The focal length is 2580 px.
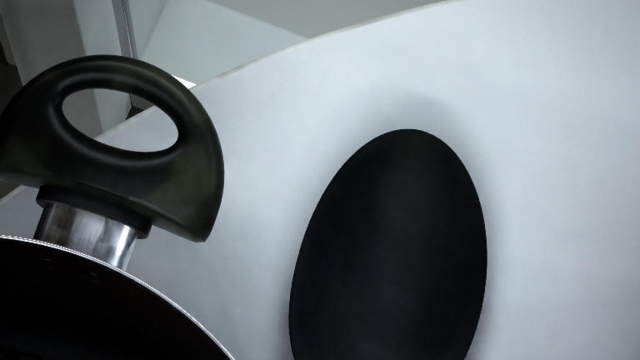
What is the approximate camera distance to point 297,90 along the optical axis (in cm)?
101.1

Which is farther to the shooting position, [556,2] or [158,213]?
[556,2]

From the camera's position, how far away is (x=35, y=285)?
0.931 meters

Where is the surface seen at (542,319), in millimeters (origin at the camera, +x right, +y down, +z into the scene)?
(85, 53, 985)

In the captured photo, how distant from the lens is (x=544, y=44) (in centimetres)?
101.8

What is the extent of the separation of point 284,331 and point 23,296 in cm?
10.2

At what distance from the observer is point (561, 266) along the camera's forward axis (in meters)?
0.991

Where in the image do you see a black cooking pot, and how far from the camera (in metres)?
[60,290], 0.930 metres

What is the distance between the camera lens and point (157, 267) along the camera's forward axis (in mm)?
989

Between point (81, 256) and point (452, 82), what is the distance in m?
0.200

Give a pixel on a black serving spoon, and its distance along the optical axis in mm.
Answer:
(369, 228), 977 mm

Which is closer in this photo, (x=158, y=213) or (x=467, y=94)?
(x=158, y=213)

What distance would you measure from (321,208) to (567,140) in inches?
4.40

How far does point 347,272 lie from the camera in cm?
97.7

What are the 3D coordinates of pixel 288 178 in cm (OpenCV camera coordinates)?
(-1.2, 0.0, 100.0)

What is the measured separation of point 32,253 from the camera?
890 mm

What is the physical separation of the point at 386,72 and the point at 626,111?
0.312 ft

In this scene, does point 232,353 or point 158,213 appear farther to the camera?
point 232,353

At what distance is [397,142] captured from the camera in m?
0.962
